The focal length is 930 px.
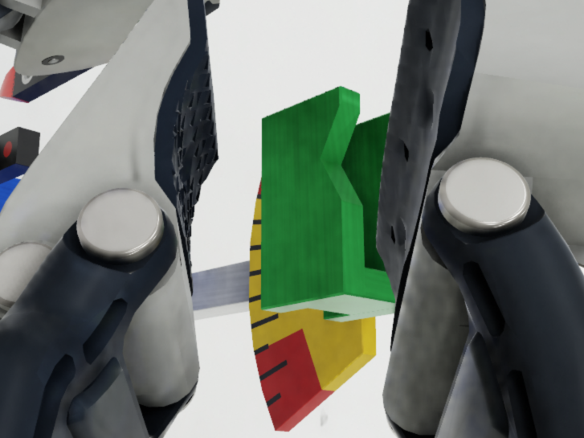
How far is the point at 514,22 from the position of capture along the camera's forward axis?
0.085 m

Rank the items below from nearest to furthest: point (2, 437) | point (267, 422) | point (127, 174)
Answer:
point (2, 437) → point (127, 174) → point (267, 422)

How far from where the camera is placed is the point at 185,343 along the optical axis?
102mm

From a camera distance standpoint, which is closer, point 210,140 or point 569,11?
point 569,11

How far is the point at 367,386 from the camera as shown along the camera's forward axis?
1.889 ft

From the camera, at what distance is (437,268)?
0.280ft

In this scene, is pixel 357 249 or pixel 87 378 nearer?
pixel 87 378

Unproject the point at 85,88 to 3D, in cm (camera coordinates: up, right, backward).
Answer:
(6.6, -10.4, -46.4)

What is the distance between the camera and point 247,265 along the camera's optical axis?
30.8 centimetres

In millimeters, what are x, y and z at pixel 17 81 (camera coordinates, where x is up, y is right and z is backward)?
(44, -87, -293)

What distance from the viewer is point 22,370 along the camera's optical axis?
0.071 metres

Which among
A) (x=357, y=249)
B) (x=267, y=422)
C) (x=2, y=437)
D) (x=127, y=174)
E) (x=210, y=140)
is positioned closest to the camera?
(x=2, y=437)

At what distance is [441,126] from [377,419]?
50.9cm

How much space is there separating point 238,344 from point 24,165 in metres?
0.206

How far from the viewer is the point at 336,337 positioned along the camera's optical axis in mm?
265

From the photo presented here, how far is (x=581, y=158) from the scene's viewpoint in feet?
0.286

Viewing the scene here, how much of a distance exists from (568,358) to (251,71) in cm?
49.4

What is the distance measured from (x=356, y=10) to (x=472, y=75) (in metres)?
0.570

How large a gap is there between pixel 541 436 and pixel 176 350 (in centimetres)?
4.4

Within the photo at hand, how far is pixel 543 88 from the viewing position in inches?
3.32

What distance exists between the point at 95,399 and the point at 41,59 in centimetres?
15.4

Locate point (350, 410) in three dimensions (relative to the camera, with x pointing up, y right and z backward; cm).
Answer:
(-11.5, 3.5, -56.1)

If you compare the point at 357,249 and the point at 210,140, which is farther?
the point at 357,249
